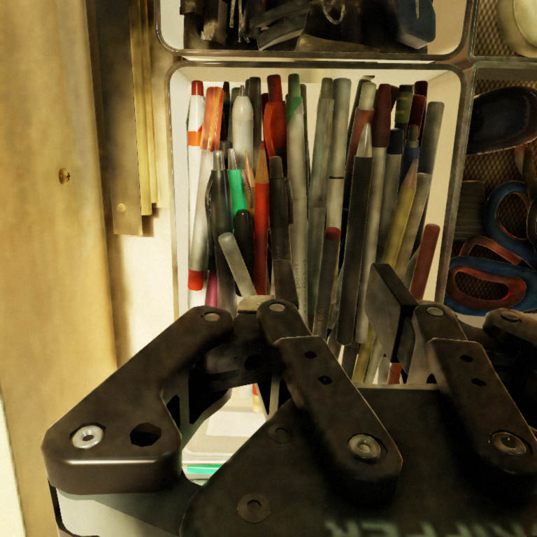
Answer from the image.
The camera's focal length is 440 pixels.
| fingertip move to the spot at pixel x=116, y=91 (inches; use signs: + is right and up and forward) | (-4.1, 2.7, 4.4) |
| pre-approach end effector alignment for the yellow pencil at pixel x=401, y=205 (inches; count right and up as positive) | (2.1, 0.4) |
| offset to the spot at pixel x=235, y=283, gripper frame (inches; positive means right and up and forward) | (-1.6, -1.4, 3.0) |
| Image up/down needed from the gripper axis for the spot at pixel x=510, y=119 | up |
| lateral correction for the spot at pixel x=510, y=119 (inches; use signs: + is right) | 4.4 |
| the yellow pencil at pixel x=401, y=205 offset from the gripper tips along pointing direction (inches) | 3.0 |
